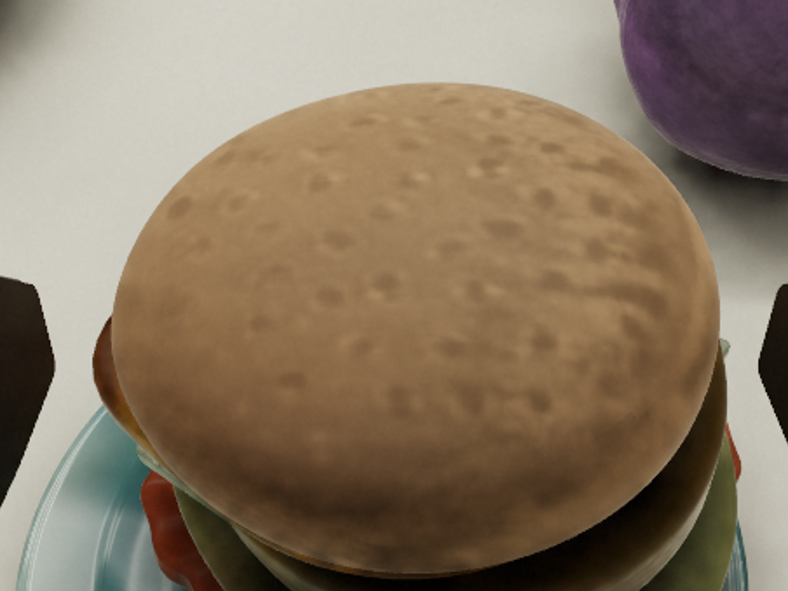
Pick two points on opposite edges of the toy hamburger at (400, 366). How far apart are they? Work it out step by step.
True size ~ 7.2 cm
Opposite edges: (92, 366), (725, 366)
Size in pixels = 725 - 92 = 633 px
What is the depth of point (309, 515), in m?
0.10
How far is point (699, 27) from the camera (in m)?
0.18
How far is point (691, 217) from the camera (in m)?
0.12
